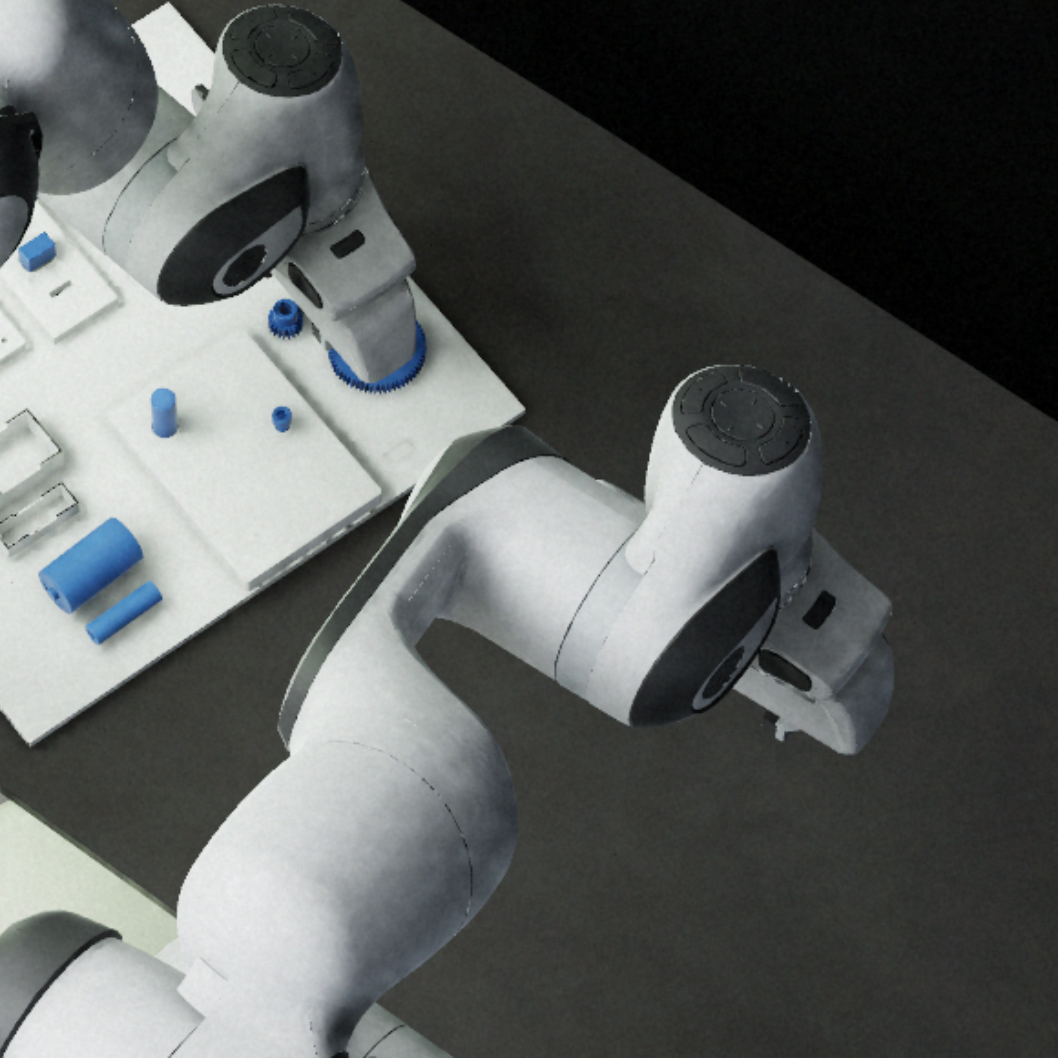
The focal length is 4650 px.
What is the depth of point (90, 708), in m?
2.853
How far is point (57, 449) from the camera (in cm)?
290.6
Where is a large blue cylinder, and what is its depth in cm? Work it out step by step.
Position in the image: (119, 553)
Edges: (49, 597), (131, 534)
Size in the image = sqrt((131 - 49)**2 + (597 - 534)**2) = 103 px
Physical size ~ 6.3 cm
Distance = focal length * physical size / size in the image = 4650 * 6.3 / 103 = 284.4 cm
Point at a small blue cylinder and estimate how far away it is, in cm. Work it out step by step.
Position in the image: (117, 615)
Edges: (89, 637), (158, 588)
Size in the image = sqrt((158 - 89)**2 + (637 - 588)**2) = 85 px
Physical size ~ 5.3 cm
Distance = focal length * physical size / size in the image = 4650 * 5.3 / 85 = 289.9 cm
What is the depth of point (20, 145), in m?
2.311
